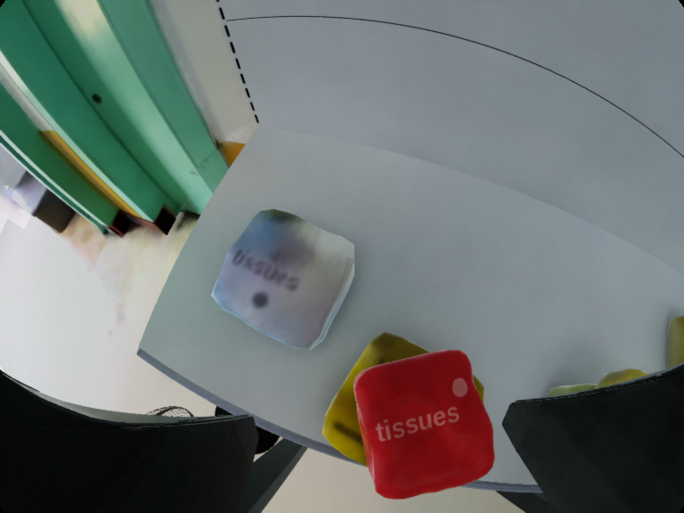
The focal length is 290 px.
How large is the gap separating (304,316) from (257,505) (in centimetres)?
31.0

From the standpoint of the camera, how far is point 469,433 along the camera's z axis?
12.6 cm

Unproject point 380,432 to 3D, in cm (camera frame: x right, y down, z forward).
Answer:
(2.0, 9.1, 13.1)

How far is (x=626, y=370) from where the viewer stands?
14.0 cm

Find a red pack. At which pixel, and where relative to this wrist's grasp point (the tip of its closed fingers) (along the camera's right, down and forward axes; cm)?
[411,452], offset (2.2, 5.4, 4.6)

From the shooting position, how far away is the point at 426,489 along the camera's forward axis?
116 millimetres

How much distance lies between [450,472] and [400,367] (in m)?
0.068

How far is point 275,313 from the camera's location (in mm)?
220

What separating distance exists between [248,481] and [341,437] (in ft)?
0.926

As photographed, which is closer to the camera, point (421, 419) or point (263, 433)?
point (421, 419)

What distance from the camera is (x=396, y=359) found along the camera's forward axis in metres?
0.202

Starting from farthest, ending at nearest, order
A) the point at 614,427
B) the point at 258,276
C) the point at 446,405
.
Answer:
1. the point at 258,276
2. the point at 446,405
3. the point at 614,427

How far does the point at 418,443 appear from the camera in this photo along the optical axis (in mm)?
130

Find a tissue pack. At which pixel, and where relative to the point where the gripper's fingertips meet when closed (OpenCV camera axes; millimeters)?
[291,267], offset (-56, -40, 154)

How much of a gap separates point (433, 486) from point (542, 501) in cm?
62.3

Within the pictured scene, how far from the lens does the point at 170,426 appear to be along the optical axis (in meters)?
0.038

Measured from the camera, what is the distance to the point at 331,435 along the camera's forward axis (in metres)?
0.184

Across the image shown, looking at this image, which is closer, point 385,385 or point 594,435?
point 594,435

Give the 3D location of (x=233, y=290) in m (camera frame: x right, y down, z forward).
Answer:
(-0.089, 0.028, 0.228)
